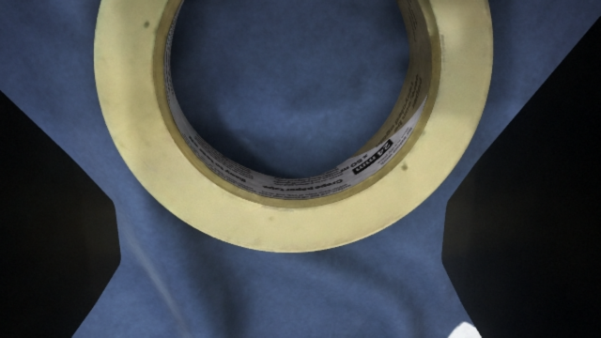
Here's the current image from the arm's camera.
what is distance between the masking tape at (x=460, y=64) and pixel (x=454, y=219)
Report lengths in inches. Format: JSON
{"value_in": 3.3}

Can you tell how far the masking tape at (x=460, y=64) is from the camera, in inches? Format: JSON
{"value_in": 6.4}

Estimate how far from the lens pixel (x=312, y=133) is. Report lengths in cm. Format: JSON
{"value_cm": 19.0}

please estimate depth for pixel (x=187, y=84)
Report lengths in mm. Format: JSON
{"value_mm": 176}

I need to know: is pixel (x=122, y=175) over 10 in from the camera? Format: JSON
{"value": false}

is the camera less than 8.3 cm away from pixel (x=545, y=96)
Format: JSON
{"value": true}

